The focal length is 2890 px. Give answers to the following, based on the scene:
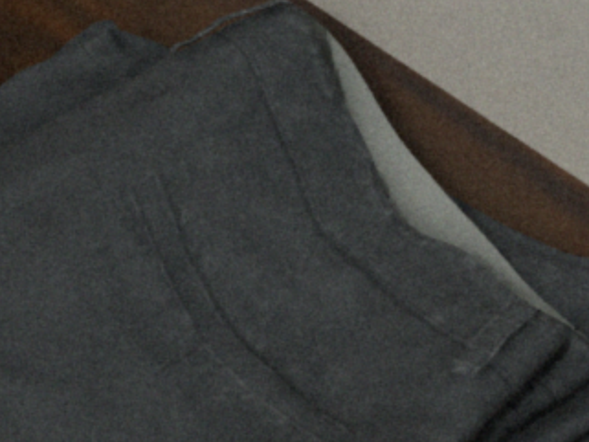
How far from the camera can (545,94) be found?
1.139m

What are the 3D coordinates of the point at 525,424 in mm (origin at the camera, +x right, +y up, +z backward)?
(84, -74, -1054)

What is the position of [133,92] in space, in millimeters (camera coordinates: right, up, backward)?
(-62, 50, -1124)

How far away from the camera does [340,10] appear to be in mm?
1207

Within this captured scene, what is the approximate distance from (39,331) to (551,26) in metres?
0.231

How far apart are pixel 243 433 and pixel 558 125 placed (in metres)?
0.207

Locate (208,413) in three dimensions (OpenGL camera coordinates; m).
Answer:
(-0.031, -0.068, -1.030)

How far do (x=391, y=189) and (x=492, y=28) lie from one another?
7.7 cm

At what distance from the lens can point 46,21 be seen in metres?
1.207

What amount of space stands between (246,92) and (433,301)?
0.117 m

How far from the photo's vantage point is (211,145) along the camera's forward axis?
3.632 ft

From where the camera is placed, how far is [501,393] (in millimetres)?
1027

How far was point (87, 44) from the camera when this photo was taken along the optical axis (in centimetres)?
114.4

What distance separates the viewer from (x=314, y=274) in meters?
1.083

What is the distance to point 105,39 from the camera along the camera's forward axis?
1.145 metres

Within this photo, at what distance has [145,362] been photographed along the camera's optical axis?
1.046 metres

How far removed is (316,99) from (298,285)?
88 mm
